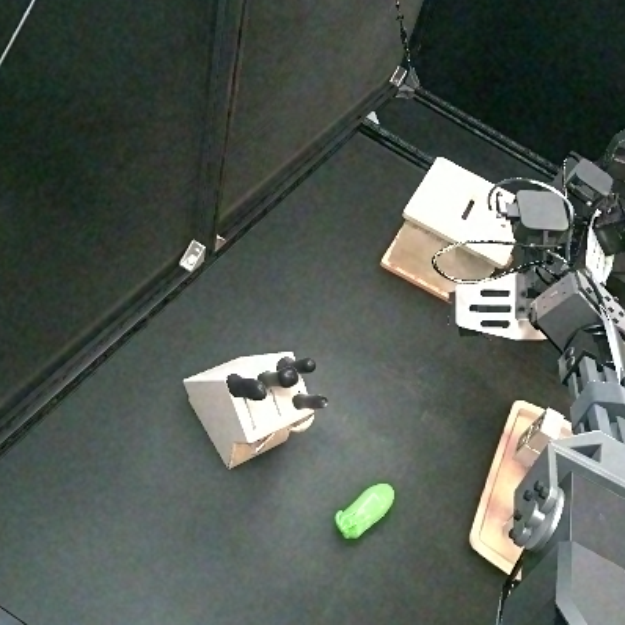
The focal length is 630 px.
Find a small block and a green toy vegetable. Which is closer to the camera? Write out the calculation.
Small block: at (540, 431), depth ≈ 70.0 cm
Green toy vegetable: at (347, 523), depth ≈ 62.3 cm
Depths: 62.3 < 70.0
Answer: green toy vegetable
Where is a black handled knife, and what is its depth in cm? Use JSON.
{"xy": [283, 376], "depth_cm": 53.3}
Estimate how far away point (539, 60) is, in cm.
106.0
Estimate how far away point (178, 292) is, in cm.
76.1
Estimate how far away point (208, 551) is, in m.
0.597
